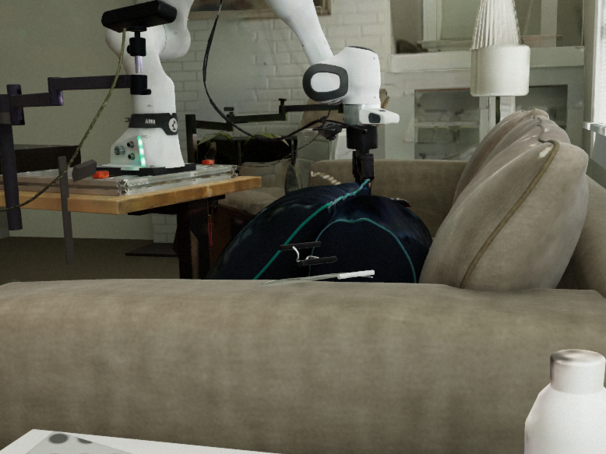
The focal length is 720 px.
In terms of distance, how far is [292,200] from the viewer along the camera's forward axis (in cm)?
114.1

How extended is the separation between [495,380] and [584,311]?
0.121 metres

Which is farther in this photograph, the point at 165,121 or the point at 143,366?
the point at 165,121

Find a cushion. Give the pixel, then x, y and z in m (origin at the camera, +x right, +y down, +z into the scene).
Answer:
[545, 218], at (0.257, -0.009, 0.755)

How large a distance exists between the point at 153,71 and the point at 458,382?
1.360 metres

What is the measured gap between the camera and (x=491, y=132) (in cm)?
235.8

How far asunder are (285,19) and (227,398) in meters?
1.161

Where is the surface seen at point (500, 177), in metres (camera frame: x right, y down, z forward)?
(0.231, -0.058, 0.837)

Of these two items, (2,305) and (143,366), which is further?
(2,305)

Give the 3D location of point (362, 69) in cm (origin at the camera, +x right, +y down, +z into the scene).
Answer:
(13.5, -35.6, 163.6)

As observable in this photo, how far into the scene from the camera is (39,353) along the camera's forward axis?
2.652 ft

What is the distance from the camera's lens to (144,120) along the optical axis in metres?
1.847

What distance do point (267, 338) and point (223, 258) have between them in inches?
17.72

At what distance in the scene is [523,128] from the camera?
1.582 m

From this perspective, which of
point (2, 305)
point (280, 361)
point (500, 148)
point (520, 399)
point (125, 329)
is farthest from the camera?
point (500, 148)

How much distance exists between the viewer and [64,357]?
79.9cm

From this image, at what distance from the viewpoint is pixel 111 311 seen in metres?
0.794

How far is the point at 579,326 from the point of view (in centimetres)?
68.2
